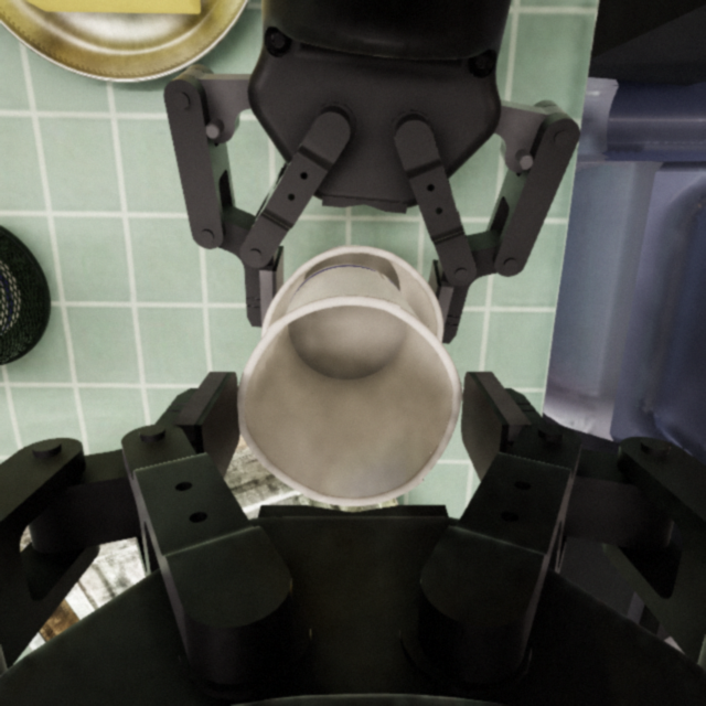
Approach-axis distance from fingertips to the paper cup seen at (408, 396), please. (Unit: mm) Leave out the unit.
42
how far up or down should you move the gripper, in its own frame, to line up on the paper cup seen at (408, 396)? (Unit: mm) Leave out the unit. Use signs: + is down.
15
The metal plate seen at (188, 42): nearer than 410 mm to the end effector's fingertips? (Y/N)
Y.
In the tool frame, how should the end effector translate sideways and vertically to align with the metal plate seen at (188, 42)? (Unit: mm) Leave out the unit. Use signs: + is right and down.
[-74, -121]
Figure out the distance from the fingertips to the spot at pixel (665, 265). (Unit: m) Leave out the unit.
0.390
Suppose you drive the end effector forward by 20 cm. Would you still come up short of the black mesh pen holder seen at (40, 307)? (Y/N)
N.
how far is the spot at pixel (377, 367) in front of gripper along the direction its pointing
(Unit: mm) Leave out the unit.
80
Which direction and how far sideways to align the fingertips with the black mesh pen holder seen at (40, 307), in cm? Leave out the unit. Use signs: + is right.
-16.5
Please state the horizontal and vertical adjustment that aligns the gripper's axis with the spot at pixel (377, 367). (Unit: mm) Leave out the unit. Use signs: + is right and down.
[12, 18]
